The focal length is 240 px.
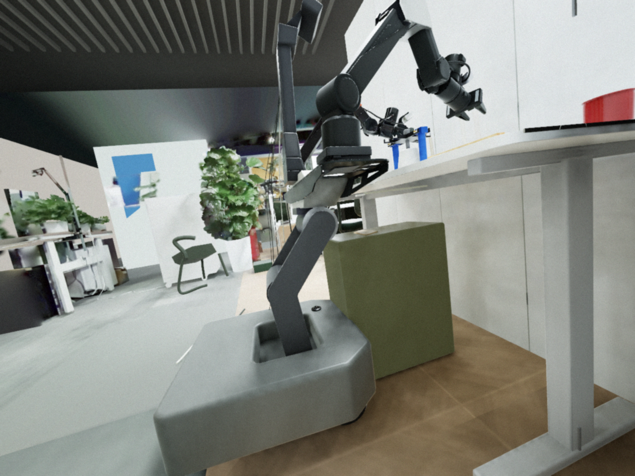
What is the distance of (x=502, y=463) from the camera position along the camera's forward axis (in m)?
0.570

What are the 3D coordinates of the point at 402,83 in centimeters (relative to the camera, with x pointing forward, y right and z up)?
(137.5, 48.8, 88.6)

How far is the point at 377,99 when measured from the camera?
5.363 feet

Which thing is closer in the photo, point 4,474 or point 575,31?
point 575,31

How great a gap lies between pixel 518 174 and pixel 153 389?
5.123 feet

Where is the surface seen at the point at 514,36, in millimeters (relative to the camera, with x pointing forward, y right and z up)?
(814, 669, 684)

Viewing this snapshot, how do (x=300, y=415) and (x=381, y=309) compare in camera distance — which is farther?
(x=381, y=309)

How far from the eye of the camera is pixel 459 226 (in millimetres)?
1176

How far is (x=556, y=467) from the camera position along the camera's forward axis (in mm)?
556

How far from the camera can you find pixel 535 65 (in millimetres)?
774

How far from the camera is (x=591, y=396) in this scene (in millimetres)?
576

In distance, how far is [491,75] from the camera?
0.906m

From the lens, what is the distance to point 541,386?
797mm

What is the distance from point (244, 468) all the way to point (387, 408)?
0.460 metres

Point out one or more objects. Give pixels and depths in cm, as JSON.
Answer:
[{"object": "olive green box", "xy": [373, 278], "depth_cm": 88.8}]

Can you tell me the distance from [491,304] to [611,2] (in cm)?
101.2

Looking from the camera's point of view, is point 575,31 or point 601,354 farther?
point 601,354

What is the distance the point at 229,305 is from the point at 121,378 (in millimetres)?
851
